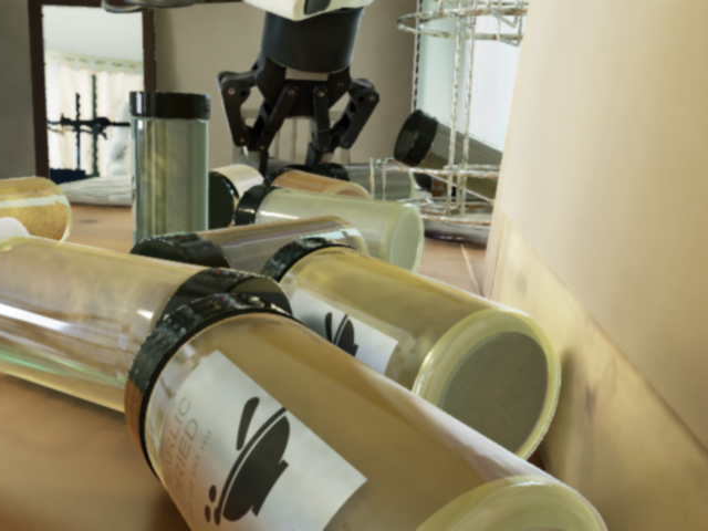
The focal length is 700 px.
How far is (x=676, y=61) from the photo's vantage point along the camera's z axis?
11.3cm

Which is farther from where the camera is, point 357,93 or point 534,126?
point 357,93

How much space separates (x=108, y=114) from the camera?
2270 millimetres

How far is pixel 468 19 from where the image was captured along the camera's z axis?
5.401 feet

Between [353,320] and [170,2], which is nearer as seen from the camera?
[353,320]

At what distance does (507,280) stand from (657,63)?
160mm

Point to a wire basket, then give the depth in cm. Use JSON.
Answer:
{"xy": [461, 228], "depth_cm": 49.9}

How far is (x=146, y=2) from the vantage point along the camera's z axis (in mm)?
499

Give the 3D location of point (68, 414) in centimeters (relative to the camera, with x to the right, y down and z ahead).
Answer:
(-7.8, 4.1, 19.0)

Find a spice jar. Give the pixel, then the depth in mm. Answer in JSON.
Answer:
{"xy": [69, 340], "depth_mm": 176}

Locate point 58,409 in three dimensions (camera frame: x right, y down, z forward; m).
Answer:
(-0.082, 0.040, 0.192)

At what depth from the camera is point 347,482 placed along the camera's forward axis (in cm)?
8.7

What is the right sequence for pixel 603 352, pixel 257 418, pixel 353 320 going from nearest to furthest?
pixel 257 418, pixel 603 352, pixel 353 320

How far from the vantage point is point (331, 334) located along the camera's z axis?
0.180 meters

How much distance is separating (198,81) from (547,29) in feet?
7.566

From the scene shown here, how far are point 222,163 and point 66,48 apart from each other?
2.039 ft

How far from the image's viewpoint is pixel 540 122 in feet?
0.767

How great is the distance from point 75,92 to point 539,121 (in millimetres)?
2281

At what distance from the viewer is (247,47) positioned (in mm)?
2413
